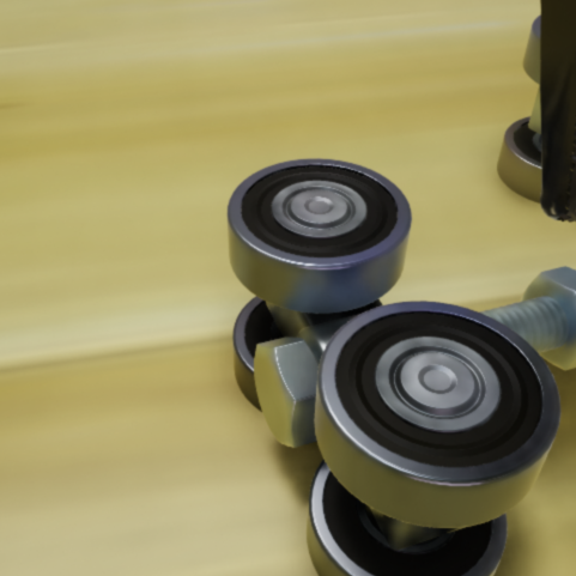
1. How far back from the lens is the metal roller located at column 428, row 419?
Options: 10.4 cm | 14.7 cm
10.4 cm
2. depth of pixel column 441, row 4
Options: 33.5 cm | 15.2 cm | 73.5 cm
33.5 cm
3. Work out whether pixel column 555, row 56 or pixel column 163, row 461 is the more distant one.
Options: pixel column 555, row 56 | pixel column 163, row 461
pixel column 163, row 461
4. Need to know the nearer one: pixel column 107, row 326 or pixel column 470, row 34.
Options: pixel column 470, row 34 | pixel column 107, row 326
pixel column 107, row 326
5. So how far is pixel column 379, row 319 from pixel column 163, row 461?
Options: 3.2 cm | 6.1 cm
6.1 cm
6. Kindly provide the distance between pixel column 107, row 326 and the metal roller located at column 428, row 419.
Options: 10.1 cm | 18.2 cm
10.1 cm
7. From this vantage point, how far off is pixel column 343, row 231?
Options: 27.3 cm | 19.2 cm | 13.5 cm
13.5 cm
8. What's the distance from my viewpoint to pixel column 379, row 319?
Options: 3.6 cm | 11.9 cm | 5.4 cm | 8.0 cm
11.9 cm
